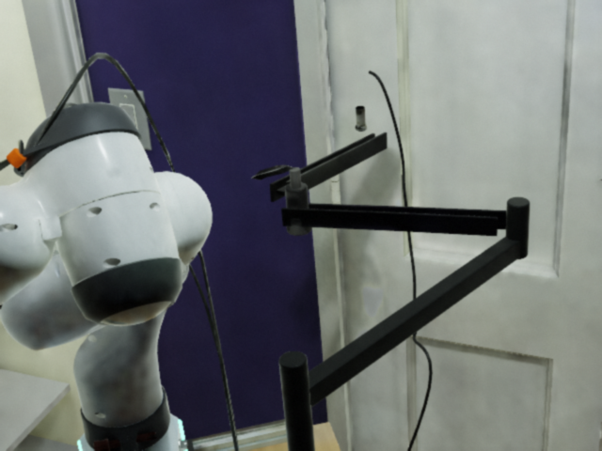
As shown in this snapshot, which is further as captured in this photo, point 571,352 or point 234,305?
point 234,305

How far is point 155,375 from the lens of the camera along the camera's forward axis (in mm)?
1298

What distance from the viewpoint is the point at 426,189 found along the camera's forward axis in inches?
69.04

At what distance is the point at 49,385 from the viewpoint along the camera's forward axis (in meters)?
2.371

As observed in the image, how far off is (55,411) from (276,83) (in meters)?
1.157

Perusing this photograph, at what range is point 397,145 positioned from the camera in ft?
5.626

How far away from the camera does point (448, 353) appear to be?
1.909 m

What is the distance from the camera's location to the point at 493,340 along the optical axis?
1833 millimetres

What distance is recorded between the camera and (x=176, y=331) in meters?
2.148

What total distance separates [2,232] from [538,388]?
4.192ft

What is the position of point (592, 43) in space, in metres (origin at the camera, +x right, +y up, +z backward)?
(0.450, 0.282, -1.500)

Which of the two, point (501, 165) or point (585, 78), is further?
point (501, 165)

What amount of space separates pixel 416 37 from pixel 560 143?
0.977 ft

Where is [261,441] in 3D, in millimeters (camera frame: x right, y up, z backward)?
(-61, -335, -1505)

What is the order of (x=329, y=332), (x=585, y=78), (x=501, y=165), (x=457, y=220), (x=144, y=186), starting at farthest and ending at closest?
(x=329, y=332), (x=501, y=165), (x=585, y=78), (x=457, y=220), (x=144, y=186)

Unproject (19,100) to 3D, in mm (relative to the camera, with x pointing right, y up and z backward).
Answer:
(-582, 260, -2004)

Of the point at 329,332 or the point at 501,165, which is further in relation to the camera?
the point at 329,332

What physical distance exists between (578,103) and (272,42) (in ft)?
1.765

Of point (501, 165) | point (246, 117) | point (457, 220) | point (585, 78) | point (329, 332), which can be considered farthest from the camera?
point (329, 332)

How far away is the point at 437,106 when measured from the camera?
1668 millimetres

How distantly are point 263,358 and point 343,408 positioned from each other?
201 mm

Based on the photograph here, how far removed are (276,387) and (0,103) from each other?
2.759ft

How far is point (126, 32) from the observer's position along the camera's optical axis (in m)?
1.825
